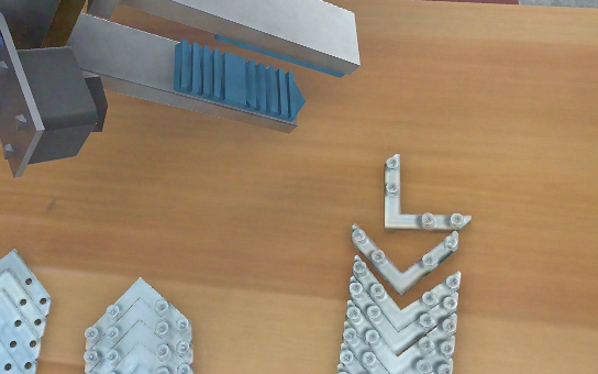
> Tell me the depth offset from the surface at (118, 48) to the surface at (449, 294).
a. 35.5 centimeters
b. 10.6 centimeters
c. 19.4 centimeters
b.
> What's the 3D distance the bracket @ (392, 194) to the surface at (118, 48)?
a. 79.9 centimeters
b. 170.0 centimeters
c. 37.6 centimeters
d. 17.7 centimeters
d.
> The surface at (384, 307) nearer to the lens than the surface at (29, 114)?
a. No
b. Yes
a.
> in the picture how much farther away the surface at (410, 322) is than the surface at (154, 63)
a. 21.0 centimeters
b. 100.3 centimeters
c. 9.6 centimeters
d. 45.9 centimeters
c.
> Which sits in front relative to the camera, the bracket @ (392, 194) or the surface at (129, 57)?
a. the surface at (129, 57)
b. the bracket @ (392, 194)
a.
